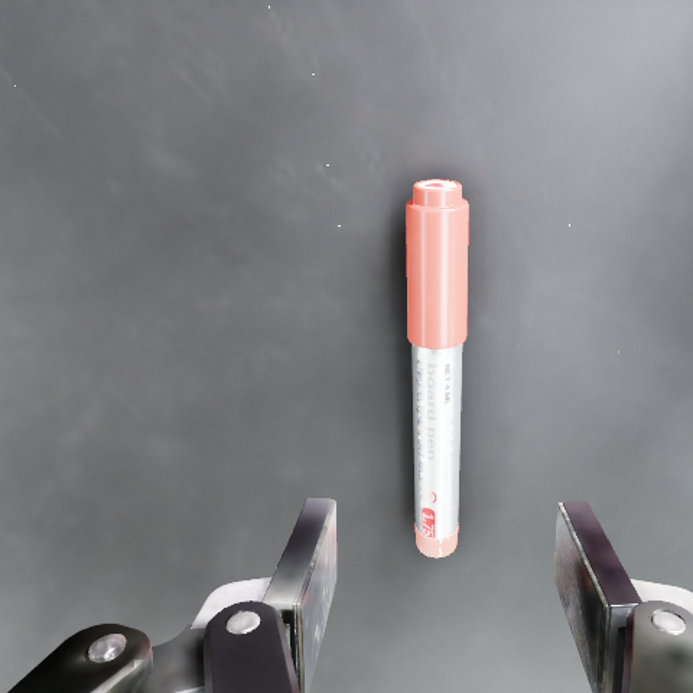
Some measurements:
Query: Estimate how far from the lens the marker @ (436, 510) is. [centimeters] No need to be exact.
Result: 21 centimeters, roughly.
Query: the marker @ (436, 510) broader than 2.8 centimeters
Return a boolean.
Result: false
